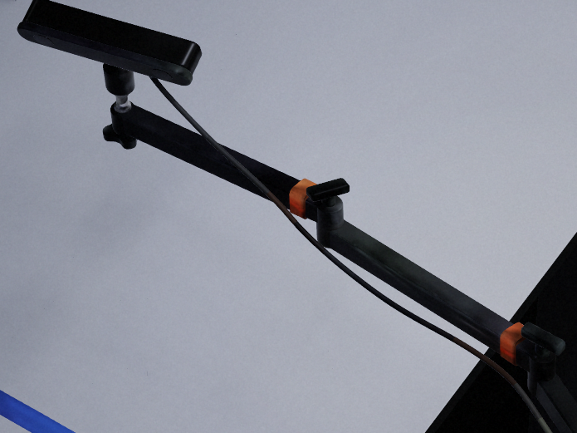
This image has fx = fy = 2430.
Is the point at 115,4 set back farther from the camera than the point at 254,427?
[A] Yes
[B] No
[A]

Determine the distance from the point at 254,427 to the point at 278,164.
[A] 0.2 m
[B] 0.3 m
[B]

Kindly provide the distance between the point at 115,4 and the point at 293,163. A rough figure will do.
0.3 m.

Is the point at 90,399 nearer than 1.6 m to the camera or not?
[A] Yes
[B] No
[B]

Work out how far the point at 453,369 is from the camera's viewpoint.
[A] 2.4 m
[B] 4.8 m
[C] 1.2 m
[A]

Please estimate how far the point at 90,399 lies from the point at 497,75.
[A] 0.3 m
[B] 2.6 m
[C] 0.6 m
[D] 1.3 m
[C]

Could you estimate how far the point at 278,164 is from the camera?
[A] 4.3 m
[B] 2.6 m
[B]

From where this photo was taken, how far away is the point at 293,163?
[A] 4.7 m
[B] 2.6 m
[B]

